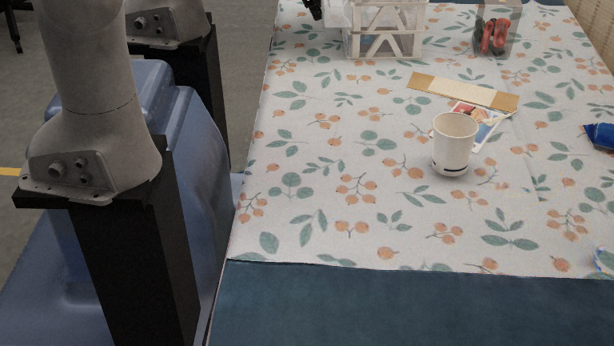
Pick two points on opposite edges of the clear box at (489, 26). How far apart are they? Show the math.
Physical size ≈ 9.6 cm
Edge pixels: (474, 23), (516, 32)
Size in the image = sqrt((516 - 474)^2 + (32 - 23)^2) = 43 px
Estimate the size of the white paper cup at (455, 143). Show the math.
Physical size ≈ 10.5 cm
Edge pixels: (455, 112), (455, 176)
Size in the image = 176 - 112 = 64 px
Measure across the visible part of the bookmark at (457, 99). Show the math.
Physical size ≈ 21.3 cm
Edge pixels: (406, 87), (514, 113)
Size in the image = sqrt((514 - 406)^2 + (113 - 87)^2) = 111 px
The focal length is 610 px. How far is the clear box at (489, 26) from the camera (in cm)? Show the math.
Depth = focal length * physical size / size in the image = 610 * 9.6 / 43 = 136.2 cm
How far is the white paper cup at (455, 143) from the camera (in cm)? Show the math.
Depth = focal length * physical size / size in the image = 610 * 10.5 / 64 = 100.1 cm
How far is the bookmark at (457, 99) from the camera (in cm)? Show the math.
Depth = focal length * physical size / size in the image = 610 * 21.3 / 111 = 117.1 cm
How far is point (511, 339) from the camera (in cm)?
75.3
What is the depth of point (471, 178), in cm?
99.6
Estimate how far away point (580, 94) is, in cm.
118.7
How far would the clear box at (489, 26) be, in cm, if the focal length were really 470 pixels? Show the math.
Depth = focal length * physical size / size in the image = 470 * 9.6 / 43 = 104.9 cm
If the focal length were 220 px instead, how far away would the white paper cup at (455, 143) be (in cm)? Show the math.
Depth = focal length * physical size / size in the image = 220 * 10.5 / 64 = 36.1 cm
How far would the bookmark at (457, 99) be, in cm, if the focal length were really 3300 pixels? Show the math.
Depth = focal length * physical size / size in the image = 3300 * 21.3 / 111 = 633.2 cm
